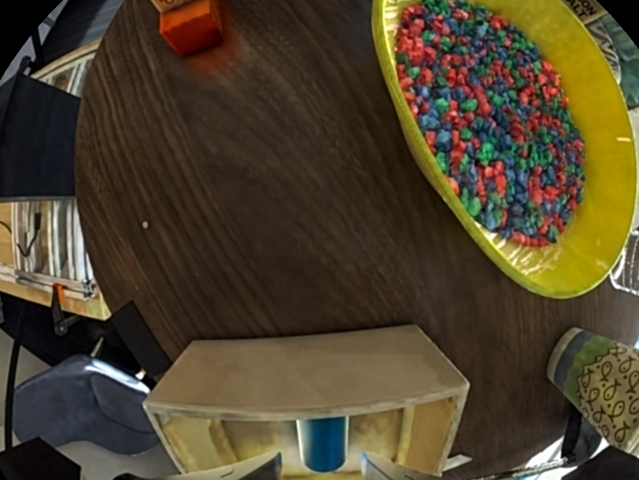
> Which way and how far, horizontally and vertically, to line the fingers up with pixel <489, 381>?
0.127 m right; 0.011 m up.
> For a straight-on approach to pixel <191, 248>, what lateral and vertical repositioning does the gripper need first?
0.070 m left; 0.103 m up.
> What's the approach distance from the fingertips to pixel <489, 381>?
Approximately 0.061 m.
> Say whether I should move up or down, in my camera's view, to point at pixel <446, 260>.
Up.
